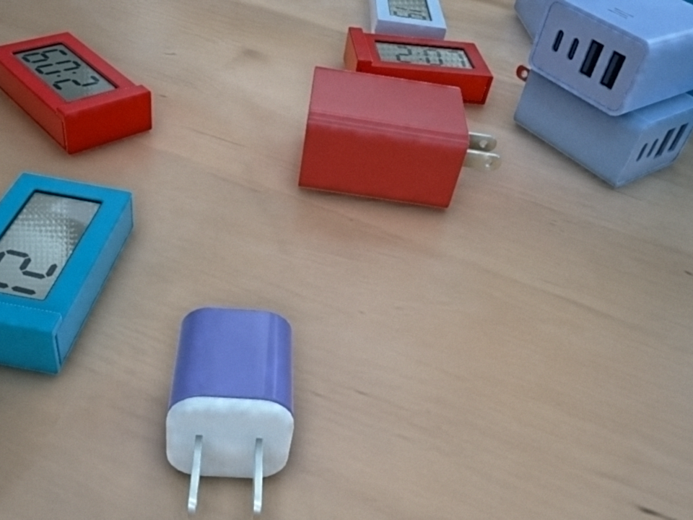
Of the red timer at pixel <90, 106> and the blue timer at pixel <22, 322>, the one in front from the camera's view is the blue timer.
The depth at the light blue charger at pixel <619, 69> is twenty-five centimetres.
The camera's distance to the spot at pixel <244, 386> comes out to fourteen centimetres.
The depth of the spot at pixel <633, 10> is twenty-six centimetres.
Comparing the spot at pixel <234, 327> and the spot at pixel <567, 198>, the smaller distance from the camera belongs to the spot at pixel <234, 327>.
